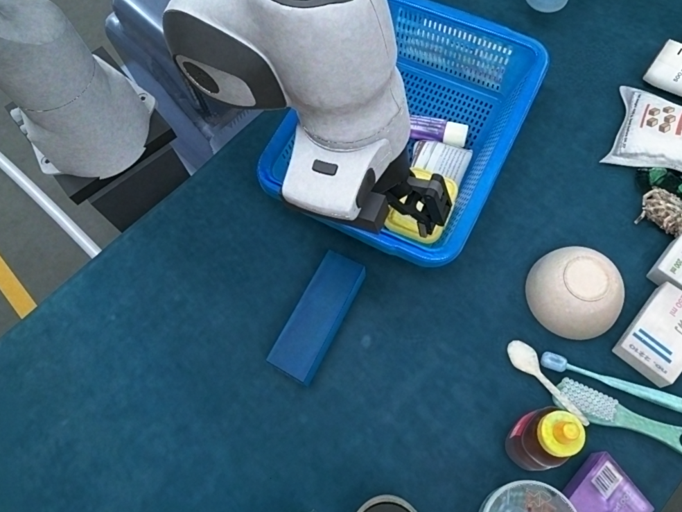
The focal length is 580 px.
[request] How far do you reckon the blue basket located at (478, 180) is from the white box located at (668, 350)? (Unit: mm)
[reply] 293 mm
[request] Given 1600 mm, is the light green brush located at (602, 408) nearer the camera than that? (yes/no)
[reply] yes
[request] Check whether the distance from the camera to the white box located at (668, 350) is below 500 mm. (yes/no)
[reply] no
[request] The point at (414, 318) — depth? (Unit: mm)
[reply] 729 mm
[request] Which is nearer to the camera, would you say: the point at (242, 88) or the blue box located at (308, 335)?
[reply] the point at (242, 88)
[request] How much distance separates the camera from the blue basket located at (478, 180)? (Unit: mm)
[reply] 687 mm
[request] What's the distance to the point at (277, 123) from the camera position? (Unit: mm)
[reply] 850 mm
